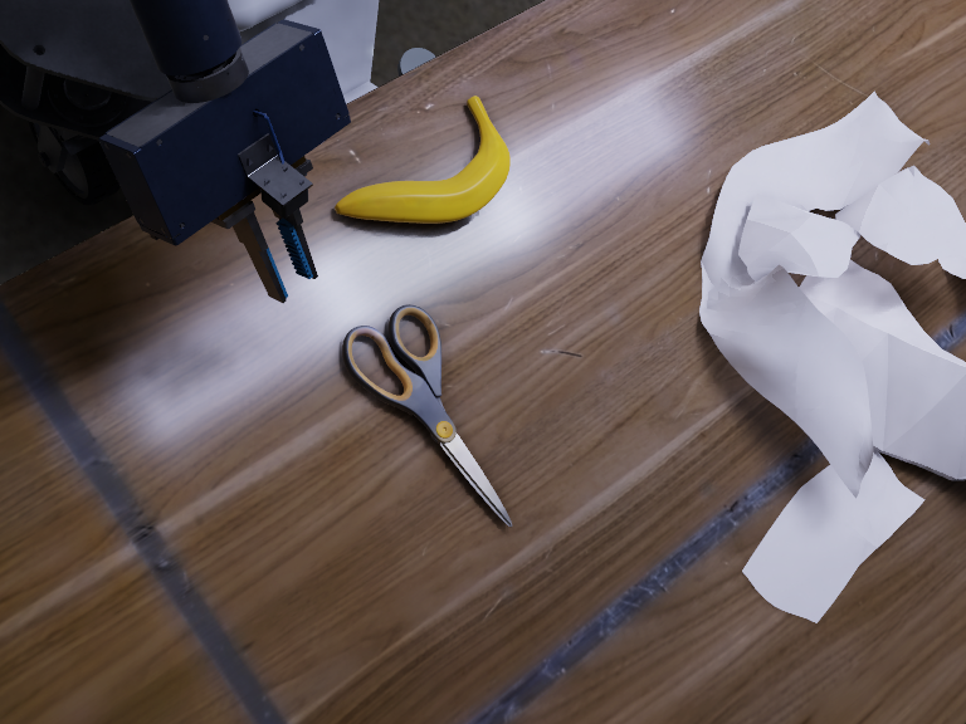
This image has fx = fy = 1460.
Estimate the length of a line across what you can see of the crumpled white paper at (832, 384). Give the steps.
Actual size ≈ 45.2 cm
Edges: (832, 124), (832, 602)
Size in the image = 602 - 124 = 478 px
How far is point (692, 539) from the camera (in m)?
1.242
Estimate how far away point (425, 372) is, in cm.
118.0
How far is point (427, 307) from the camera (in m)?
1.209
